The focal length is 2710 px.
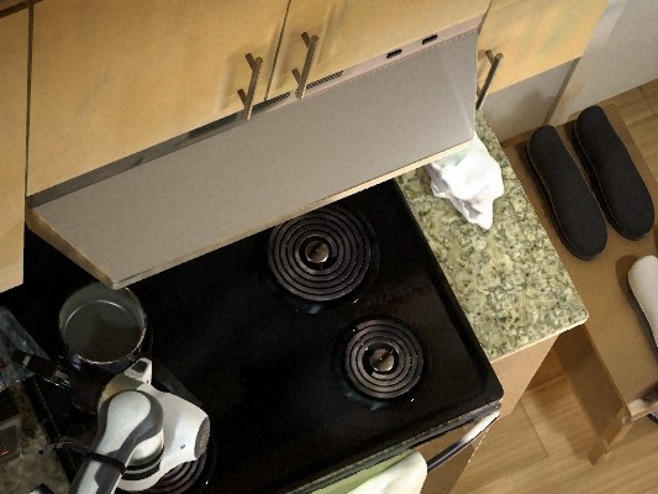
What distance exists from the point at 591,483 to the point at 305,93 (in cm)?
197.1

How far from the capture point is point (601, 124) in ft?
18.073

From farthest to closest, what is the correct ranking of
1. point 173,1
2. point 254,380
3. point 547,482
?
point 547,482, point 254,380, point 173,1

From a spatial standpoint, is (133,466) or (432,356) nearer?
(133,466)

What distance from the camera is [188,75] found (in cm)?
375.1

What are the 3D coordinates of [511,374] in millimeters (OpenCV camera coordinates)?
(356, 249, 5296)

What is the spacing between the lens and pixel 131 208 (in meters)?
4.003

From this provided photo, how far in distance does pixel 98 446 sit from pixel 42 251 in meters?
0.706

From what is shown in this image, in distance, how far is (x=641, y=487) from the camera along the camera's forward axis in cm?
579.1

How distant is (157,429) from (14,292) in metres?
0.679

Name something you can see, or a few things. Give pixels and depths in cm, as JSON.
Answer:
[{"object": "burner", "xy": [394, 356], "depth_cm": 486.9}]

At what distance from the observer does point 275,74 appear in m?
3.907

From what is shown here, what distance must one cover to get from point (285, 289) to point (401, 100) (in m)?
0.836

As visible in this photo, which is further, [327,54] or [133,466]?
[133,466]

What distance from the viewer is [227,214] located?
159.21 inches

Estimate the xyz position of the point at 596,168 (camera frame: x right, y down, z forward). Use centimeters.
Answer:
(54.3, -15.9, 550.0)

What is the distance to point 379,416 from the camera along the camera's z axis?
480.3cm

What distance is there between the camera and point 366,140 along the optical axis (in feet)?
13.467
